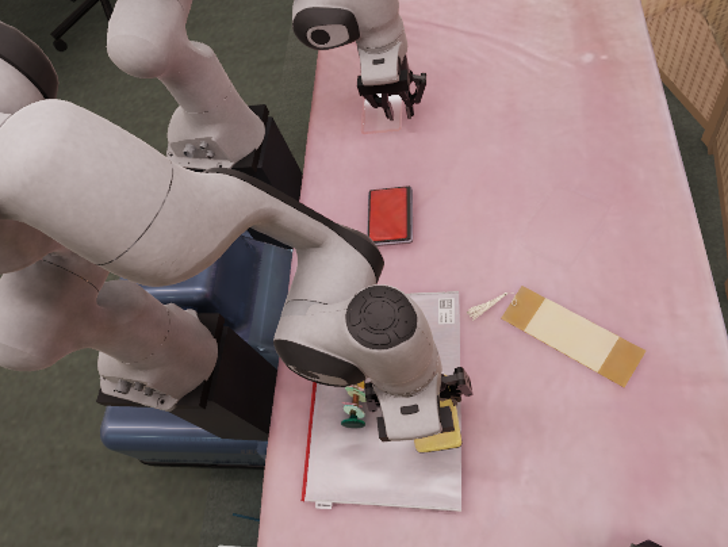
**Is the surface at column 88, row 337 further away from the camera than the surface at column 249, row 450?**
No

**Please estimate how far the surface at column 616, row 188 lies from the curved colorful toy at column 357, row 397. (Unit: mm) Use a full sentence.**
Going straight from the surface at column 616, row 188 to the curved colorful toy at column 357, row 397 covers 581 mm.

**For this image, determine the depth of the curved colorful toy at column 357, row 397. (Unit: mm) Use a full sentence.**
The curved colorful toy at column 357, row 397 is at a depth of 958 mm.

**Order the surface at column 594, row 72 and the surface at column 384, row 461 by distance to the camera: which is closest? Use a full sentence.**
Of the surface at column 384, row 461 and the surface at column 594, row 72, the one nearer the lens is the surface at column 384, row 461.

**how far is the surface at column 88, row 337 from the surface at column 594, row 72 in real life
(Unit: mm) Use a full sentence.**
The straight-line distance between the surface at column 594, row 72 and the surface at column 88, row 337 is 1029 mm.

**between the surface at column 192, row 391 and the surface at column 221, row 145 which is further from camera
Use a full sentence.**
Of the pair the surface at column 192, row 391 and the surface at column 221, row 145, the one farther out is the surface at column 221, row 145.

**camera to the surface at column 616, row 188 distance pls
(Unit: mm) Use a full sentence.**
The photo places the surface at column 616, row 188 at a depth of 1052 mm.

